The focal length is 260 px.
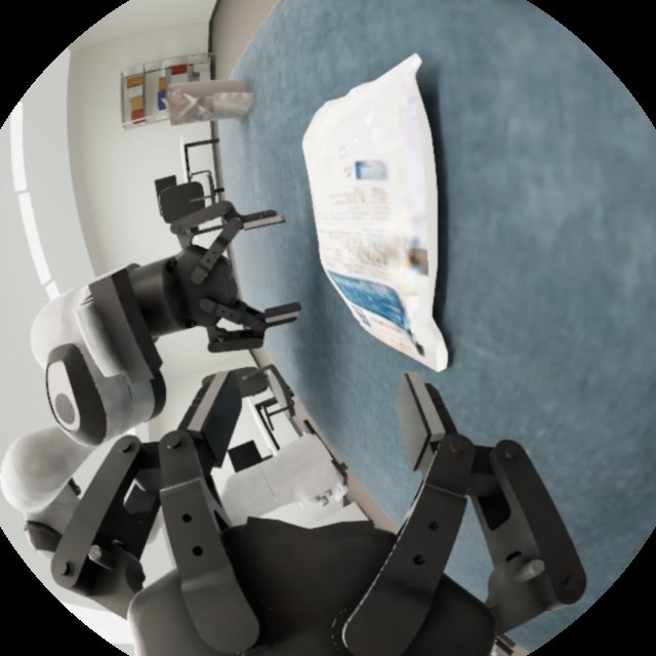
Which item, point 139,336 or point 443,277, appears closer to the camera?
point 443,277

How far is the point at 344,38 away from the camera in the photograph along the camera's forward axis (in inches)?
4.61

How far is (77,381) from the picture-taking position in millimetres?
165

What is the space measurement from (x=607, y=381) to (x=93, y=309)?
0.316 metres

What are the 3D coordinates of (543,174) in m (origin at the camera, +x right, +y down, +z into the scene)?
(0.093, -0.066, 0.073)

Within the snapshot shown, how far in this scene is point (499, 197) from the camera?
97 mm

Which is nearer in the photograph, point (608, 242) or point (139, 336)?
point (608, 242)

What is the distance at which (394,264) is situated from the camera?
0.137 metres

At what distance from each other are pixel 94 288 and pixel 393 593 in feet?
0.751

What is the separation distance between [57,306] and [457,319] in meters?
0.364

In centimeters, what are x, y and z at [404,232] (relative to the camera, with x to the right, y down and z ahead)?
(3.9, -4.9, 12.7)

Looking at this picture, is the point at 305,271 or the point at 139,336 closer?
the point at 139,336

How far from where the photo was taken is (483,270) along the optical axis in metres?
0.122

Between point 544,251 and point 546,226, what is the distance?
12mm

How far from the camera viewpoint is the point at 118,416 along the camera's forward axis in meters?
0.202

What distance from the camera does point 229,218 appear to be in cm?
21.0

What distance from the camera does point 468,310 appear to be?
0.138 meters
